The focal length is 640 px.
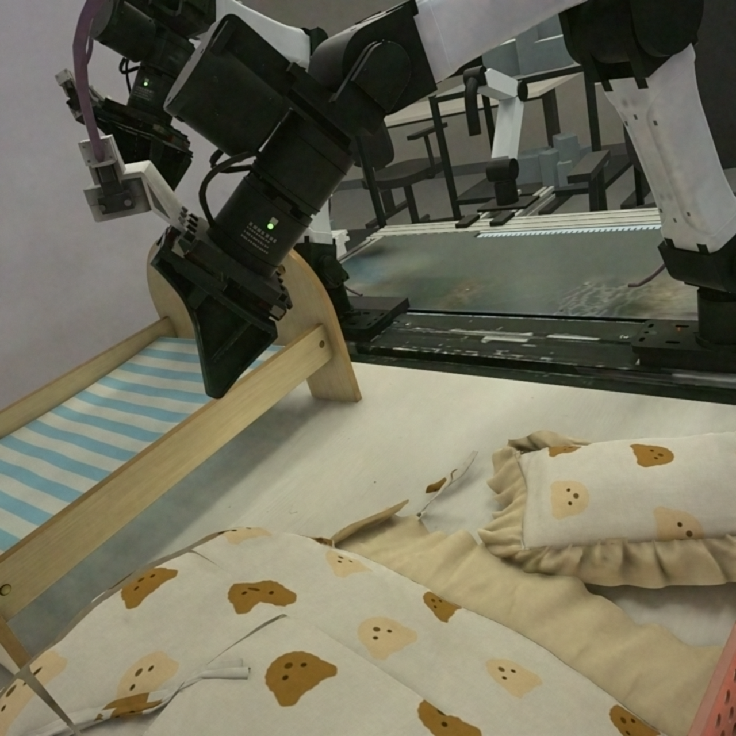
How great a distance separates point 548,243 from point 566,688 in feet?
3.14

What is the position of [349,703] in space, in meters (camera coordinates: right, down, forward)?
(-0.009, 0.171, 0.323)

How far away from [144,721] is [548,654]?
254mm

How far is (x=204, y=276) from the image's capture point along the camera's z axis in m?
0.43

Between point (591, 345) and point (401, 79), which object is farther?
point (591, 345)

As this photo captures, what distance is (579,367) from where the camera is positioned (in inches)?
31.60

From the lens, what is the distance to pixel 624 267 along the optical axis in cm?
102.1

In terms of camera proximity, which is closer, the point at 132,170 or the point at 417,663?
the point at 417,663

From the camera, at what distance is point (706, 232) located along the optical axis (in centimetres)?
61.2

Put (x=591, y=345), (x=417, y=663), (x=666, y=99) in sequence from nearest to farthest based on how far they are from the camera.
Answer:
(x=417, y=663) < (x=666, y=99) < (x=591, y=345)

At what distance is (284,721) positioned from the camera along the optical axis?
1.025ft

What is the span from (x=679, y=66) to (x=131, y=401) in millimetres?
741

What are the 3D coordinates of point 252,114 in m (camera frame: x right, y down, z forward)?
(-0.073, -0.161, 0.403)

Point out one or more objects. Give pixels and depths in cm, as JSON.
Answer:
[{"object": "small white bear print pillow", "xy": [621, 493], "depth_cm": 49.6}]

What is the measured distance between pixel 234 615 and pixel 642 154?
0.53m

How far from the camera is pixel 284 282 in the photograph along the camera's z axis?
838 mm

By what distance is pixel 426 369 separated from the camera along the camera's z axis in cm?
93.4

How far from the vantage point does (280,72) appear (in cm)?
41.2
